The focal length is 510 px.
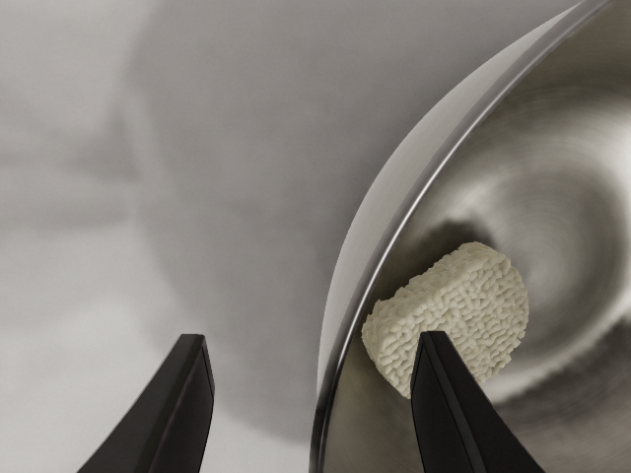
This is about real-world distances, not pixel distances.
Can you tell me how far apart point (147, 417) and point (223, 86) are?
0.106 metres

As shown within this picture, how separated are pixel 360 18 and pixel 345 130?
3.6 cm

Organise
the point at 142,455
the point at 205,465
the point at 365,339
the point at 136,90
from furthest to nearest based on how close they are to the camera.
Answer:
the point at 205,465
the point at 365,339
the point at 136,90
the point at 142,455

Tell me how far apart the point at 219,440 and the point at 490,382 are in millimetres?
116

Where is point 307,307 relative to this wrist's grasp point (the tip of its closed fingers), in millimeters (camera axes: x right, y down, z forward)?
(-2, -1, 68)

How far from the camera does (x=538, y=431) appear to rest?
22.0cm

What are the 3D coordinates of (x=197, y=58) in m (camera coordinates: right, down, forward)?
(-0.037, -0.056, 0.158)

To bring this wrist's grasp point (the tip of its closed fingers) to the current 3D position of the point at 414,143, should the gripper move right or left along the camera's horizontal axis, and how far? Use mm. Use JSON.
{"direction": "right", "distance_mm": 22}

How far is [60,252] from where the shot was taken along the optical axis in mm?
167

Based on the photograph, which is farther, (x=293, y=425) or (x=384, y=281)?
(x=293, y=425)

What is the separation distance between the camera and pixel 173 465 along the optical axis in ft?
0.329

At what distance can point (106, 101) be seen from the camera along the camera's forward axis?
0.513 ft

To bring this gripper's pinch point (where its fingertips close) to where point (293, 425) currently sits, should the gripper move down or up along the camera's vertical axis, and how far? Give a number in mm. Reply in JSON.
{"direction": "down", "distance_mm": 50}

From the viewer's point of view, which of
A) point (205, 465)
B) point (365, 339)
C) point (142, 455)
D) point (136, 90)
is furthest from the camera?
point (205, 465)

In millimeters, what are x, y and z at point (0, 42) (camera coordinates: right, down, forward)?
(-91, -56, 145)

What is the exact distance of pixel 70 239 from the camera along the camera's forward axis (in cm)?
16.7

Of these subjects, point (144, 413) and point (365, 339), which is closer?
point (144, 413)

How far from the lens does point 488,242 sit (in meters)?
0.194

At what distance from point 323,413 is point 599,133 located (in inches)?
6.26

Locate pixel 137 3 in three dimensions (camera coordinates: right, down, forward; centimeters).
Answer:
(-5.3, -6.9, 15.0)

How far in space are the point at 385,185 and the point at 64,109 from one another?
0.347 feet

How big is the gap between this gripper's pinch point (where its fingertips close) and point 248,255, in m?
0.065

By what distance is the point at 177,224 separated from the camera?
0.568 ft

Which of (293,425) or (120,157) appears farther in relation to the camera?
(293,425)

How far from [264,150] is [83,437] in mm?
127

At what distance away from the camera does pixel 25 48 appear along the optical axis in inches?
5.79

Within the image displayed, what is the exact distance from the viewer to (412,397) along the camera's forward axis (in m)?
0.128
